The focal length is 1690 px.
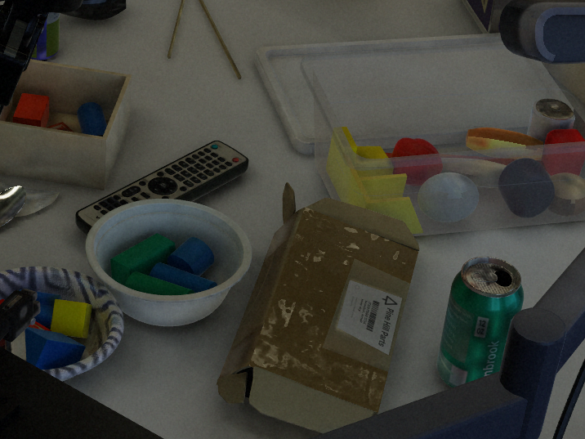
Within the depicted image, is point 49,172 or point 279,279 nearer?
point 279,279

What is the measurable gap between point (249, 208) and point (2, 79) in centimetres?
49.3

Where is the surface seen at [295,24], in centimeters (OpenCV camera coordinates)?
(0.4, -23.7, 205.7)

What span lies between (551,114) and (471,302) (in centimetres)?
42.8

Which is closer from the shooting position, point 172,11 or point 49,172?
point 49,172

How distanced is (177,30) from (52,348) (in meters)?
0.64

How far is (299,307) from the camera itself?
1.53 meters

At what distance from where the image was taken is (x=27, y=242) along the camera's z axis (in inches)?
65.75

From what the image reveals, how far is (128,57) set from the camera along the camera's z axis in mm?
1959

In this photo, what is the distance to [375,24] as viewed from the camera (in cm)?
207.7

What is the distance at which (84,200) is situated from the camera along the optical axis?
1.73 meters

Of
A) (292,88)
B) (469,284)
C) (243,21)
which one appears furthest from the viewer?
(243,21)

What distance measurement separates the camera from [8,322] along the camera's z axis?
4.252 feet

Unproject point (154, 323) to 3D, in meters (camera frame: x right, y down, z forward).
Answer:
(-0.128, 0.096, 1.570)

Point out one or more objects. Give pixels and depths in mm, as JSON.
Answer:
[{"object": "metal cutlery", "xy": [17, 194], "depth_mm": 1699}, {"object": "yellow cube", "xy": [68, 317], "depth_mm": 1534}, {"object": "brown cardboard package", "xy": [344, 284], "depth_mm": 1576}]

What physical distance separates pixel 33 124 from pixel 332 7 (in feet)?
1.57

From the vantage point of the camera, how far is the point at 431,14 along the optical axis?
6.929ft

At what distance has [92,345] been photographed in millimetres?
1551
